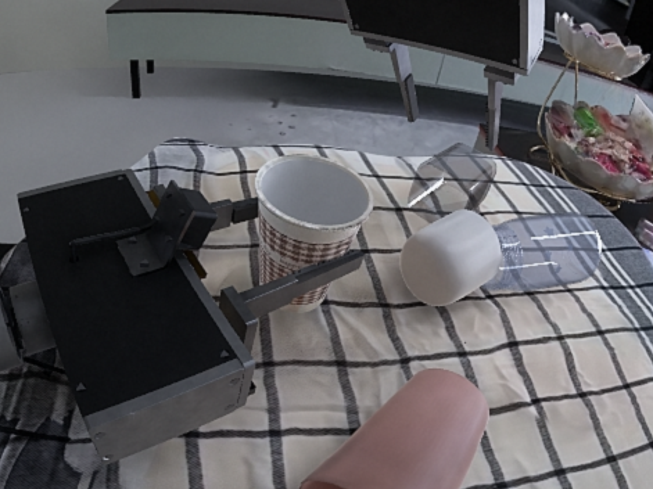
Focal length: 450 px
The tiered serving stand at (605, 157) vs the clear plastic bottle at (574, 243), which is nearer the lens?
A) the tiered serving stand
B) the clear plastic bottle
B
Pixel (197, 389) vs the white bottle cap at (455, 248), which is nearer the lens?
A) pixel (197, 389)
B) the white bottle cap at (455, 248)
A
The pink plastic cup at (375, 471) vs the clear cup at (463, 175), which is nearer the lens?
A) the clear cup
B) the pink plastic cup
B
